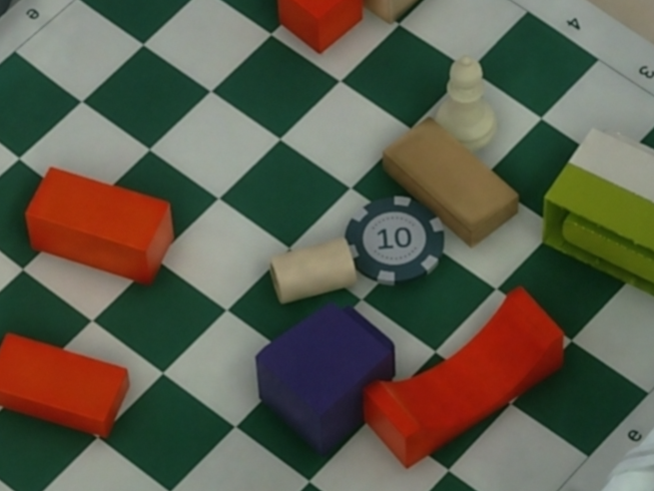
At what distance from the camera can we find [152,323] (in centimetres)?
134.5

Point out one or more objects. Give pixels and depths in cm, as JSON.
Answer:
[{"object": "long red block", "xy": [73, 230], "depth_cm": 134.0}, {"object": "poker chip", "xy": [416, 247], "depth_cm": 135.6}, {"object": "purple toy brick", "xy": [330, 363], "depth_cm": 129.5}, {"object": "flat red block", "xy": [33, 363], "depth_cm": 132.2}]

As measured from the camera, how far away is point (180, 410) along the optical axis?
1.323 metres

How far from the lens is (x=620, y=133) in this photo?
4.551 feet

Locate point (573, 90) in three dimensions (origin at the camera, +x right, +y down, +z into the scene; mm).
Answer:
(100, -63, 1399)

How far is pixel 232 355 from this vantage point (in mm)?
1336

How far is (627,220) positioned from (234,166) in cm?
16.5

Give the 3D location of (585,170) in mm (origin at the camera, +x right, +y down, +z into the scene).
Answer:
(100, -29, 1340)

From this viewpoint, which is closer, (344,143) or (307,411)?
(307,411)

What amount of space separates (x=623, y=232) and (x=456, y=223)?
0.230 ft

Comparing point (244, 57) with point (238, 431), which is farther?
point (244, 57)

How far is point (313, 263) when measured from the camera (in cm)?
133.6

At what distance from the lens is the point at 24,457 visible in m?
1.314

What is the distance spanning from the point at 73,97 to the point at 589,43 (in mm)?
212

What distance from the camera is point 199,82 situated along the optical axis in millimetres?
1408

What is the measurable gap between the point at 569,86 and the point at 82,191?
0.206m

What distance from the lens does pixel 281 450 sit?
1.312 metres
